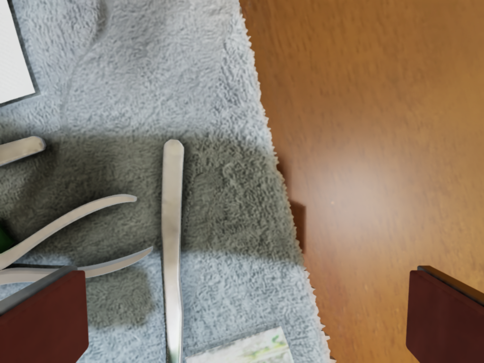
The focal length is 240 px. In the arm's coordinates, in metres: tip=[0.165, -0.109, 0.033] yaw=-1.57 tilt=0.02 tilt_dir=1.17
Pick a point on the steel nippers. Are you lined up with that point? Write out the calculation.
Steel nippers: pixel (5, 256)
Spot straight below the gripper: (246, 252)
Gap right in the image ≈ -0.108 m
Gap up in the image ≈ 0.000 m
Image right, in the arm's axes = (cos(yaw), sin(yaw)) = (cos(-1.57), sin(-1.57)) = (0.001, -1.000)
Image up, in the arm's axes = (-sin(yaw), cos(yaw)) = (1.000, 0.001)
Move = gap right × image right + gap up × image up = -0.108 × (0.001, -1.000) + 0.000 × (1.000, 0.001) = (0.000, 0.108) m
New position = tip + move = (0.165, -0.109) + (0.000, 0.108) = (0.165, -0.001) m
Distance to move = √(0.000² + 0.108²) = 0.108 m
Lined up (within 0.02 m)? 0.108 ≥ 0.02, so no
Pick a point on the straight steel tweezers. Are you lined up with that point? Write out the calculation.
Straight steel tweezers: pixel (175, 168)
Spot straight below the gripper: (246, 252)
Gap right in the image ≈ -0.032 m
Gap up in the image ≈ 0.040 m
Image right, in the arm's axes = (cos(yaw), sin(yaw)) = (cos(-1.57), sin(-1.57)) = (0.001, -1.000)
Image up, in the arm's axes = (-sin(yaw), cos(yaw)) = (1.000, 0.001)
Move = gap right × image right + gap up × image up = -0.032 × (0.001, -1.000) + 0.040 × (1.000, 0.001) = (0.040, 0.032) m
New position = tip + move = (0.165, -0.109) + (0.040, 0.032) = (0.205, -0.077) m
Distance to move = √(0.040² + 0.032²) = 0.051 m
Lined up (within 0.02 m)? 0.051 ≥ 0.02, so no
